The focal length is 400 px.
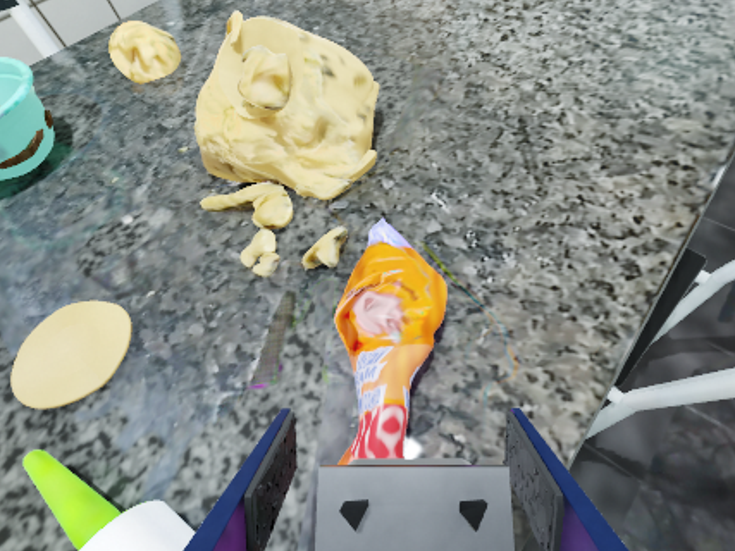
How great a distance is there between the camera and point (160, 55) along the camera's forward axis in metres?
0.445

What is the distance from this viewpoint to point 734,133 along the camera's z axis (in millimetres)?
312

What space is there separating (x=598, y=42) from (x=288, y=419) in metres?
0.472

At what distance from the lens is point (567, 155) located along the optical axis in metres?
0.321

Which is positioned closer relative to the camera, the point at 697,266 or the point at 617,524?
the point at 697,266

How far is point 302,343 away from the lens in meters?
0.258

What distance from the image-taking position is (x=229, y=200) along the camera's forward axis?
12.68 inches

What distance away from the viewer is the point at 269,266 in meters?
0.288

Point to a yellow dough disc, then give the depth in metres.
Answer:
(83, 348), 0.273 metres

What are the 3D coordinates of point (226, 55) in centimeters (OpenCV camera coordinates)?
(-10.4, -16.4, 31.0)

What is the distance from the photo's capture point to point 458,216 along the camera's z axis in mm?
300

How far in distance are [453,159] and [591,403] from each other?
0.215m

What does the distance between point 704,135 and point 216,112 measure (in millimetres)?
396

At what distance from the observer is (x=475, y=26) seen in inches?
17.46

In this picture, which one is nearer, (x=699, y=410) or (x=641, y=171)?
(x=641, y=171)

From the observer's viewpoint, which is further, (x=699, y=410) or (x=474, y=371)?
(x=699, y=410)

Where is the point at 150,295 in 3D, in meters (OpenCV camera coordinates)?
(-0.153, 0.014, 0.294)

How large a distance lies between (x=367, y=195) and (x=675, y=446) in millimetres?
910
